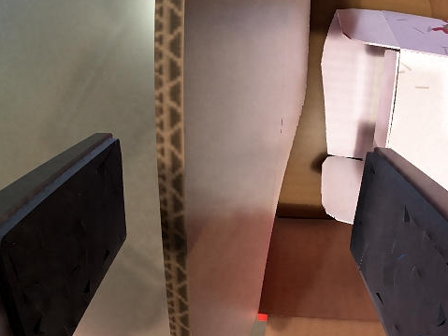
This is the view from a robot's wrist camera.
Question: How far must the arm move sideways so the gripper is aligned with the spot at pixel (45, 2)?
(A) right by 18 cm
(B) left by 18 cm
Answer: (B)

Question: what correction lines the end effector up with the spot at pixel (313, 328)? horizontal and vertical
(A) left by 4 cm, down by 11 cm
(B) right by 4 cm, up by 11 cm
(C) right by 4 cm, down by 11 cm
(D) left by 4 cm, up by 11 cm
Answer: (C)

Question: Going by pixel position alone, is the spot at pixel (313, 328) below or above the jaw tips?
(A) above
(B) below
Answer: (B)

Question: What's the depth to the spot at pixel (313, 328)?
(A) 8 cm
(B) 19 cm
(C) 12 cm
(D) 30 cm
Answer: (B)

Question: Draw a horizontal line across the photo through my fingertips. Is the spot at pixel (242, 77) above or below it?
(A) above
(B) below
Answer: (A)

